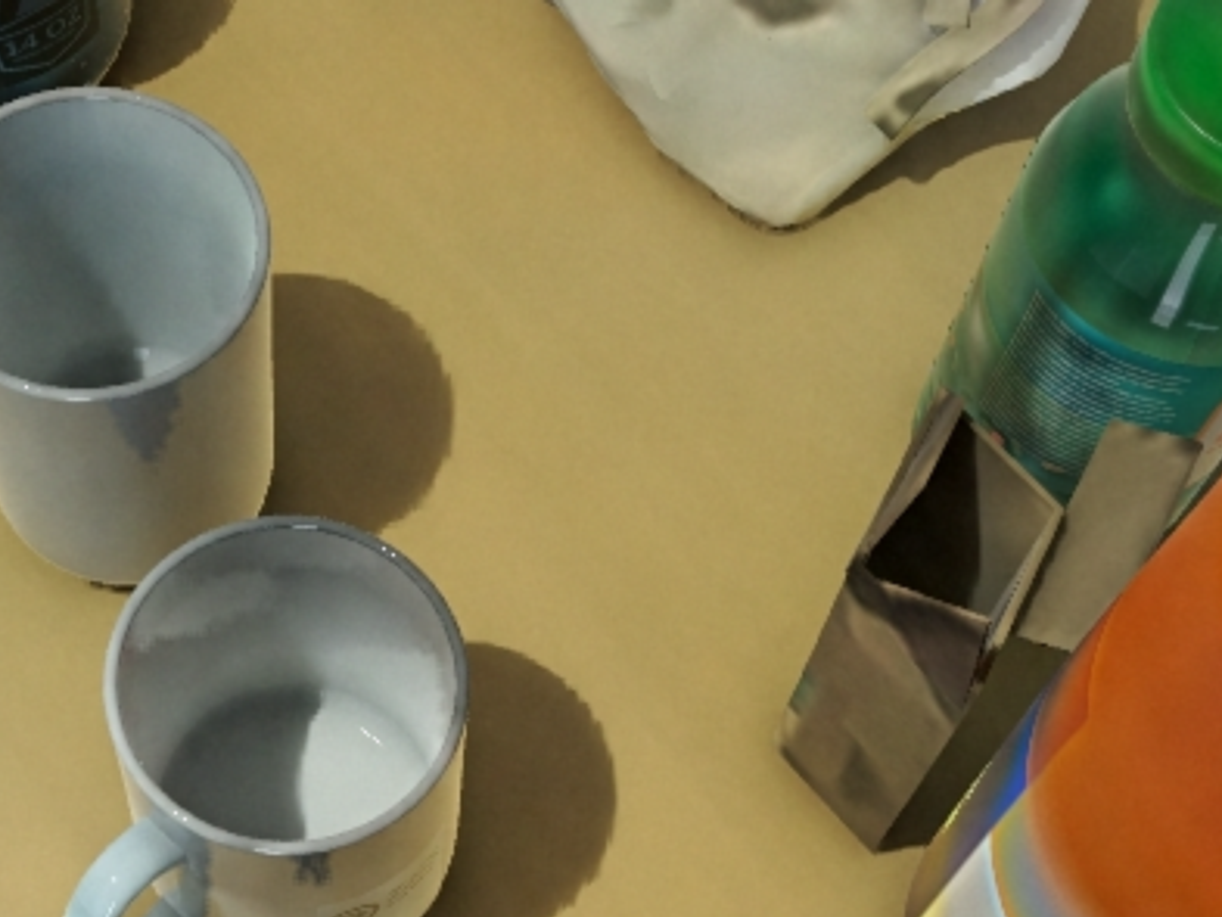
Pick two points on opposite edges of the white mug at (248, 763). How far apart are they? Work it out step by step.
Actual size ≈ 8.7 cm
Edge pixels: (111, 741), (460, 799)
Size in the image = √((460 - 111)² + (799 - 741)²) = 354 px
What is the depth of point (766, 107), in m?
0.691
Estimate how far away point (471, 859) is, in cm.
62.9
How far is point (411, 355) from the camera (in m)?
0.685
